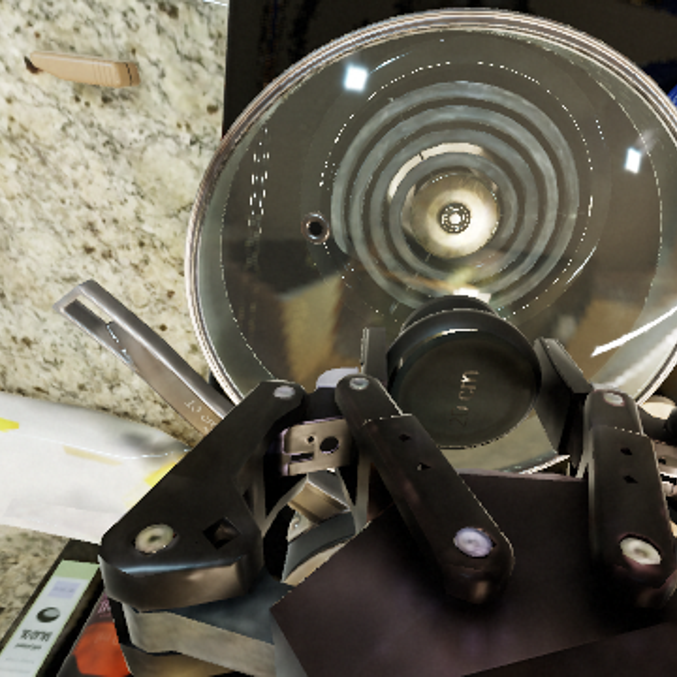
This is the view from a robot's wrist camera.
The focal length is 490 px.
Under 50 cm from my fingertips to the light brown block seen at (111, 66)?
=> Yes.
sideways and vertical correction to aim the gripper at the white plastic bag seen at (51, 463)? No need to be exact.
=> 31 cm to the left and 19 cm down.
From this vantage point, how far off is the white plastic bag seen at (51, 463)? No need to be exact.
=> Roughly 42 cm.
